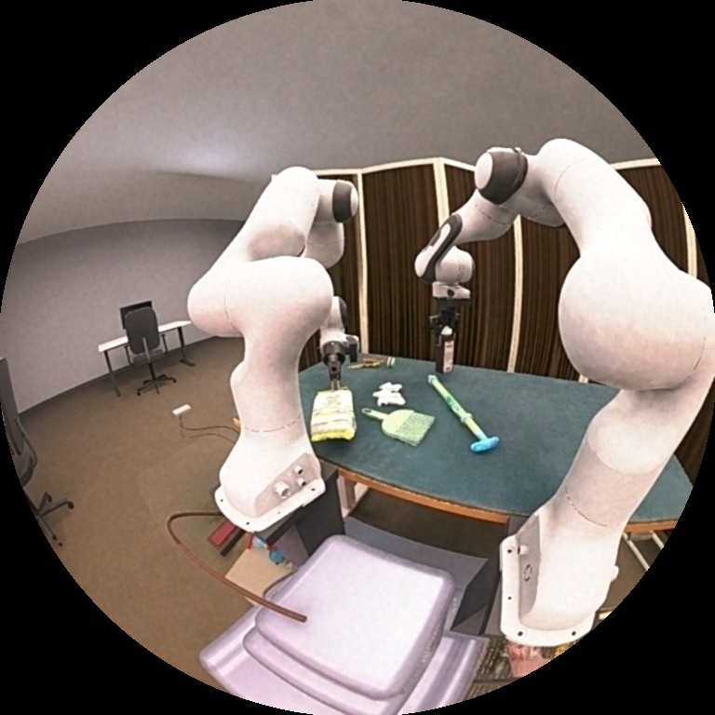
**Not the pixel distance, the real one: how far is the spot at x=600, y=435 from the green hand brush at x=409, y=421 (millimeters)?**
~485 mm

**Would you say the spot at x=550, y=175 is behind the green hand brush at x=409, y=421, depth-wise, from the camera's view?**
No

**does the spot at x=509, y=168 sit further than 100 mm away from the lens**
Yes

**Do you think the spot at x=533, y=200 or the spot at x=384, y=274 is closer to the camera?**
The spot at x=533, y=200

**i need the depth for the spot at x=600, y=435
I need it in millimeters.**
~149 mm

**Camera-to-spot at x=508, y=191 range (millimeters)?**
~265 mm

